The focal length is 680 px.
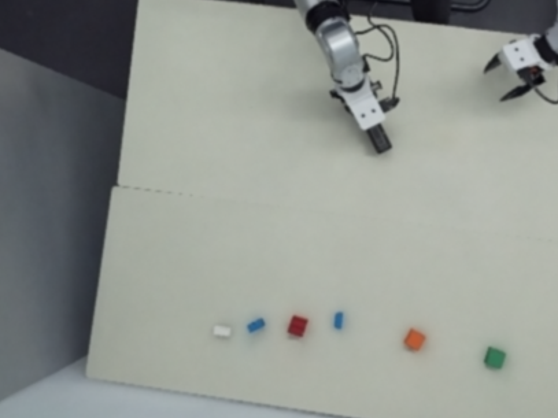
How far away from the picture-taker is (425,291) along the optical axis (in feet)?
4.318

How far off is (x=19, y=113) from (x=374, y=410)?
37.47 inches

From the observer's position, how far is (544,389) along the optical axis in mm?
1286

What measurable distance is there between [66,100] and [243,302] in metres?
0.725

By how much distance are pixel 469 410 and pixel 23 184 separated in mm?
999

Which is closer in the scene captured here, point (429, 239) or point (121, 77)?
point (429, 239)

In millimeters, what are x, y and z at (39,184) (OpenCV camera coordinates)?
(-510, -54, 1501)

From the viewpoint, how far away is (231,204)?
136.8cm

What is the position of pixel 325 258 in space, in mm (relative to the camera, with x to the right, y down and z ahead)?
(93, 97, 1343)

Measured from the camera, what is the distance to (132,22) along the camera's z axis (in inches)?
86.39

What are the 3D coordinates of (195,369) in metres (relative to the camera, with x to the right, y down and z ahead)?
(-0.163, 0.316, 1.382)

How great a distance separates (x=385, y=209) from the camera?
1.325m

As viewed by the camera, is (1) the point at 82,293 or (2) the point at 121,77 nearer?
(1) the point at 82,293

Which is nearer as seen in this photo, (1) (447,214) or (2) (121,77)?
(1) (447,214)

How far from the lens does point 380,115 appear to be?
1.173 meters

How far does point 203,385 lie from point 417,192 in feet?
1.866

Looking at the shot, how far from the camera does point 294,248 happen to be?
4.434 feet

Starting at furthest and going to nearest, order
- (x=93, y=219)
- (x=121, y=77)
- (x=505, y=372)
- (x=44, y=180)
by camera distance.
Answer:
(x=121, y=77)
(x=93, y=219)
(x=44, y=180)
(x=505, y=372)

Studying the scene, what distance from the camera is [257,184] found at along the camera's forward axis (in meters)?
1.361

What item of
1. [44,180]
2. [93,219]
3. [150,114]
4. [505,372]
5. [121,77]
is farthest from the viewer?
[121,77]

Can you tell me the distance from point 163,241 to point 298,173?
0.991 feet

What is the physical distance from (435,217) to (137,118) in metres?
0.628

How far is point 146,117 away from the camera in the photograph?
139.1 centimetres
